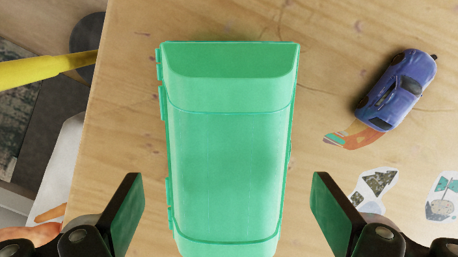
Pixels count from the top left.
jaw alignment to pixel (x=391, y=16) = right 5.1 in, up 3.4 in
gripper nearer the blue toy car seen at (x=381, y=104) vs pixel (x=280, y=53) = pixel (x=280, y=53)
pixel (x=391, y=16) distance along gripper axis = 3.4 in
tip-to-pixel (x=328, y=62) offset = right 3.4 in, up 2.0 in, forward 3.4 in
